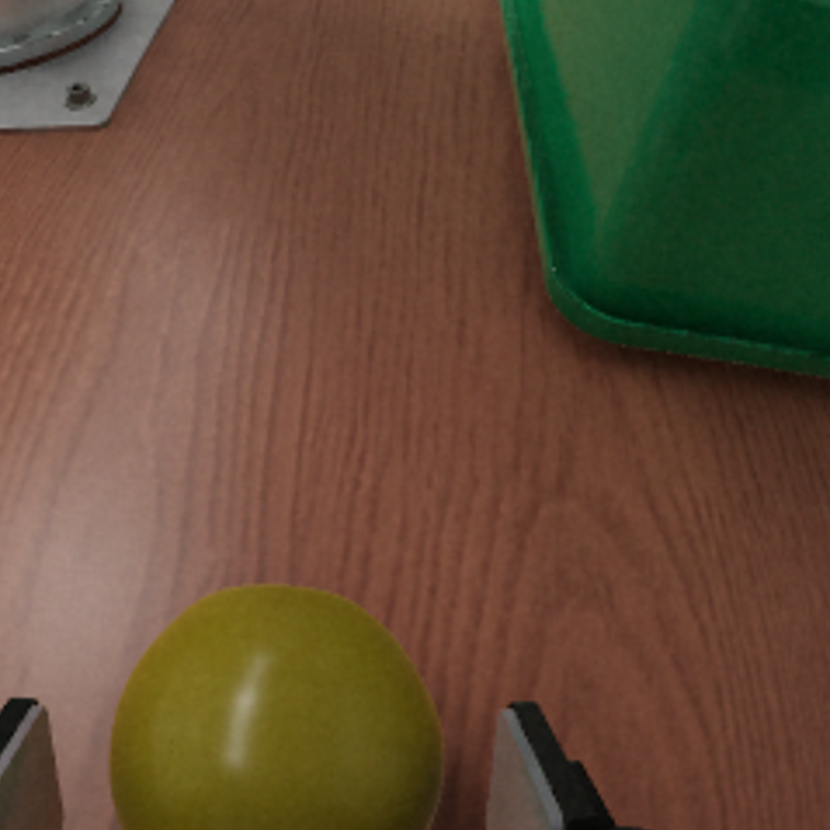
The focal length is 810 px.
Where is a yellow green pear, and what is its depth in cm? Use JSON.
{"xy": [227, 776], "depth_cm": 12.1}
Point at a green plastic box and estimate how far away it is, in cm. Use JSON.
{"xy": [793, 98], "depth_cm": 18.8}
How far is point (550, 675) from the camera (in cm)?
19.4
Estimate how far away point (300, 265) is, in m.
0.277
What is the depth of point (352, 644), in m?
0.139
